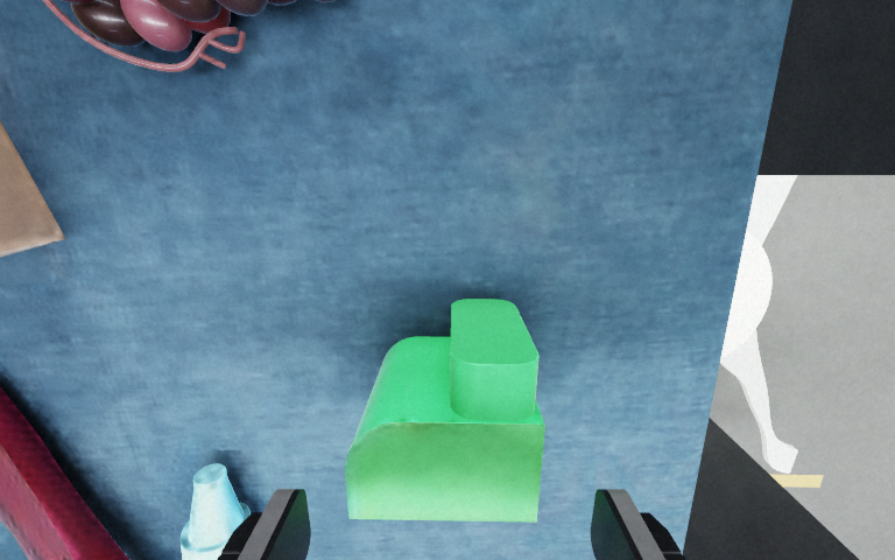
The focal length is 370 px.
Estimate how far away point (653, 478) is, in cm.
19.1
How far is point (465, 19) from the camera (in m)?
0.136
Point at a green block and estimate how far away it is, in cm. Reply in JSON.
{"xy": [488, 422], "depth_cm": 11.1}
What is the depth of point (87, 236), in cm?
16.0
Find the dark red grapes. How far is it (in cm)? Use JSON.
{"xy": [166, 25], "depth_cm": 12.1}
